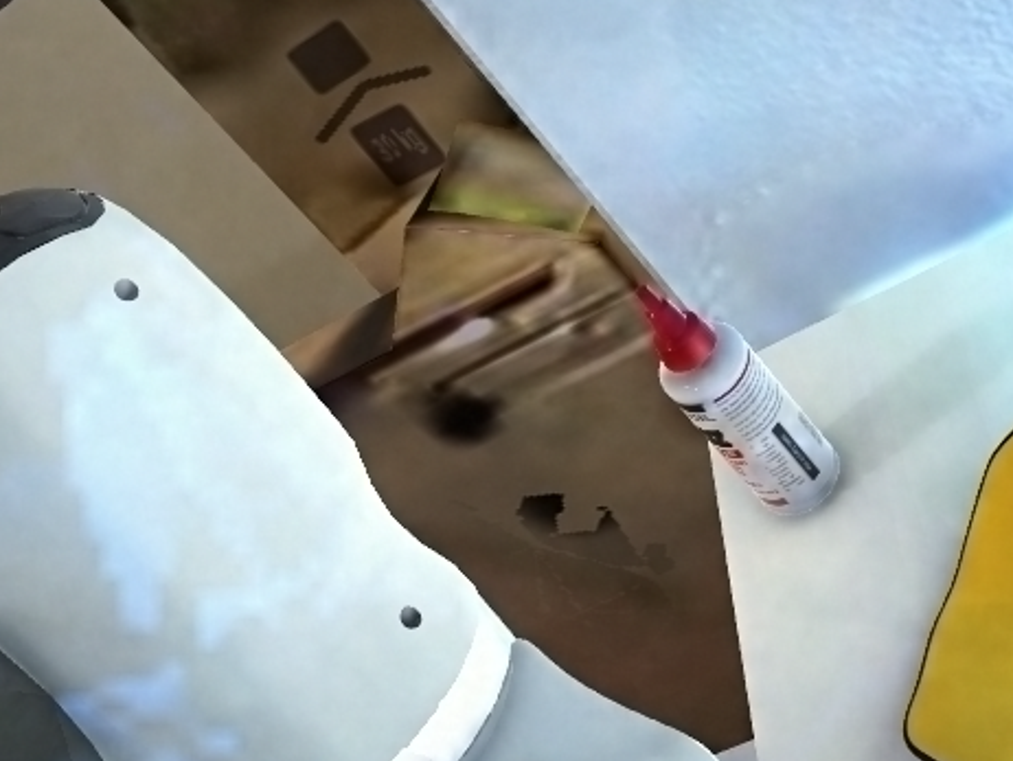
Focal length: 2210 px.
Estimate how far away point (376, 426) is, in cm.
146.2
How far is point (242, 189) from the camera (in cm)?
218.0
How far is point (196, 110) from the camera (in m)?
2.114
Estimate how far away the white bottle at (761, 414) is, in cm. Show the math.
Physical size ≈ 4.0 cm
Endpoints: (717, 451), (787, 394)
Size in the image = √((787 - 717)² + (451 - 394)²) = 90 px
Distance from the camera = focal length × physical size / size in the image = 2210 × 4.0 / 90 = 98.2 cm
